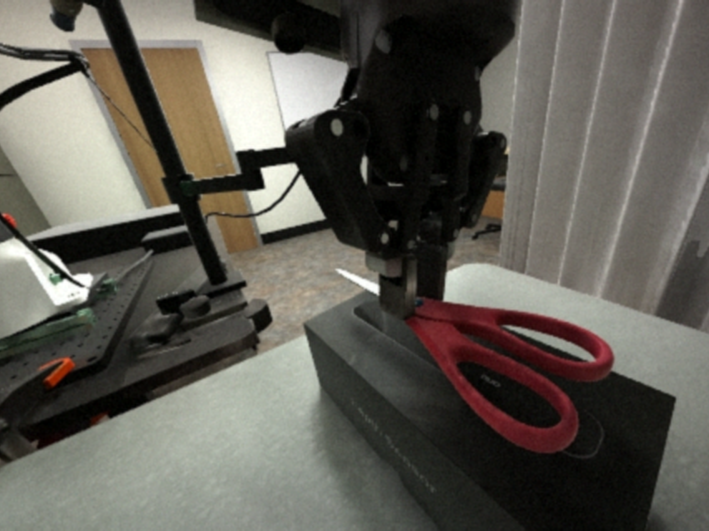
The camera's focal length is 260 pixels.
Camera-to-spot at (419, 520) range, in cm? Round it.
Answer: 15
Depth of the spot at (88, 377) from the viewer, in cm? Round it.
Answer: 30
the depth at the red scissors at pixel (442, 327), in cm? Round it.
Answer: 13
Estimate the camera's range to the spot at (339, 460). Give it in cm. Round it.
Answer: 19
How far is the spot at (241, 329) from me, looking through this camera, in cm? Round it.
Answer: 34
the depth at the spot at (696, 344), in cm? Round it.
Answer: 23
